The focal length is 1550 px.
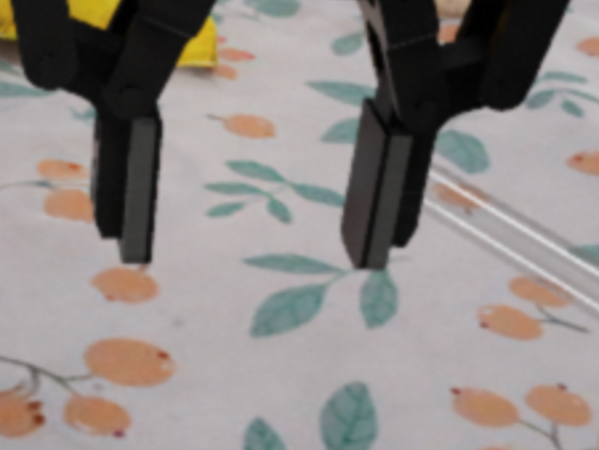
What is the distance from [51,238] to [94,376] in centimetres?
8.8

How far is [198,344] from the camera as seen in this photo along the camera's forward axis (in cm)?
51.2

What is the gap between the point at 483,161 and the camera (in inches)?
26.74

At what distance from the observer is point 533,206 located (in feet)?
2.116

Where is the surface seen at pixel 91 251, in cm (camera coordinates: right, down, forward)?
(-7.5, 1.0, 55.7)

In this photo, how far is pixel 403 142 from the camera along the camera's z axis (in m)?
0.357

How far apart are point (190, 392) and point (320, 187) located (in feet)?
0.538

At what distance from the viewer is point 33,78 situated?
0.332 metres

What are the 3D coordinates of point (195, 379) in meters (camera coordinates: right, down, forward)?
(-0.033, 0.049, 0.494)

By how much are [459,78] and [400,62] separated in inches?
0.69

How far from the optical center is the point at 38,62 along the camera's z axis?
0.330m

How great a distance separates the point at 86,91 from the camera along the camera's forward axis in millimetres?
341

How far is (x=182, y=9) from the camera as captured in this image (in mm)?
326

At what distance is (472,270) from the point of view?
23.08 inches

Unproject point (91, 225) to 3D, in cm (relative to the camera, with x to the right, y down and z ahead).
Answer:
(-7.7, 0.0, 57.5)

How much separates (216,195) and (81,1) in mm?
141
